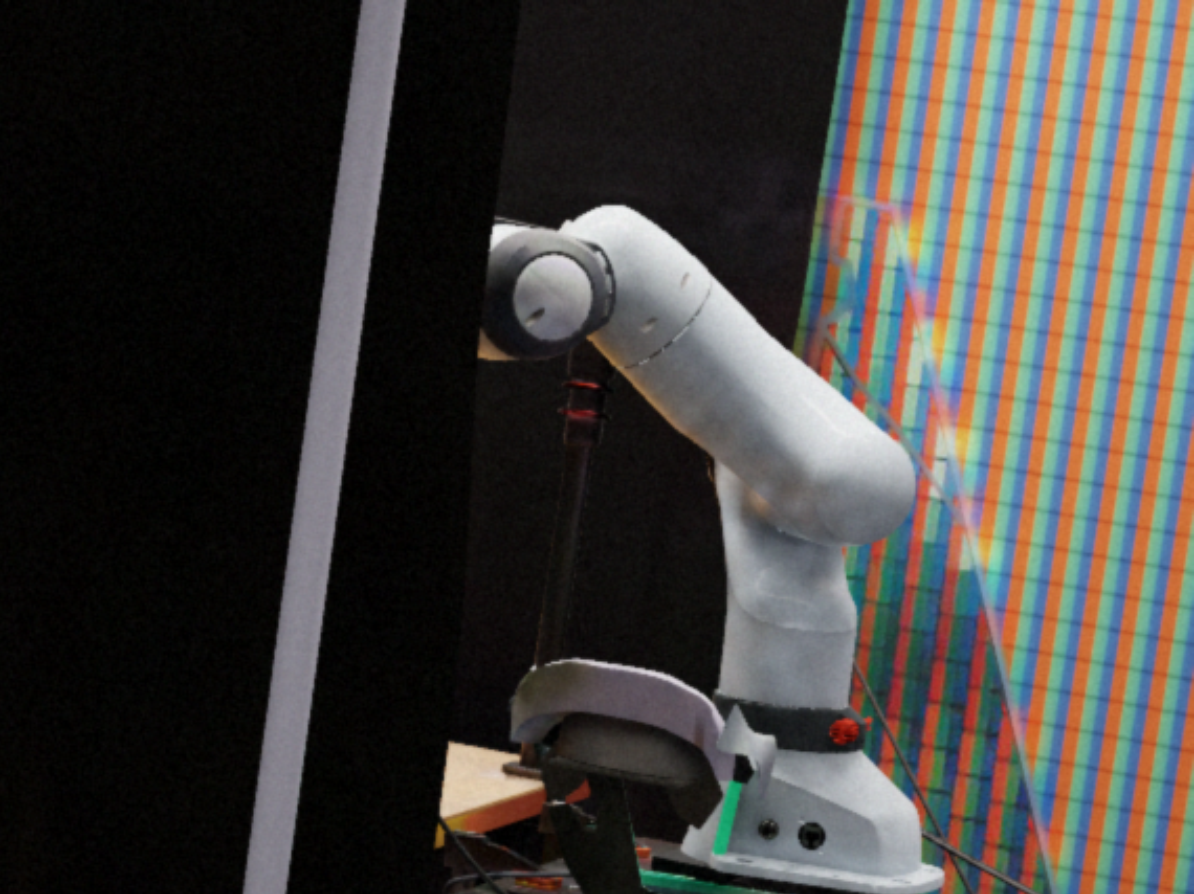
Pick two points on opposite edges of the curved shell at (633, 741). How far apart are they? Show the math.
Physical size ≈ 22.3 cm
Edges: (511, 717), (772, 769)
Apparent size = √((772 - 511)² + (769 - 717)²) = 266 px
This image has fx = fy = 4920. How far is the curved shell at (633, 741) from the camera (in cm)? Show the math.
Depth = focal length × physical size / apparent size = 4920 × 22.3 / 266 = 412.5 cm
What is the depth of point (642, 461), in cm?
490.2
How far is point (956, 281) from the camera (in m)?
4.882
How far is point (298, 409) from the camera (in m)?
3.542
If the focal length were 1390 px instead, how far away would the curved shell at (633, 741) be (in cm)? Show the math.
Depth = focal length × physical size / apparent size = 1390 × 22.3 / 266 = 116.5 cm
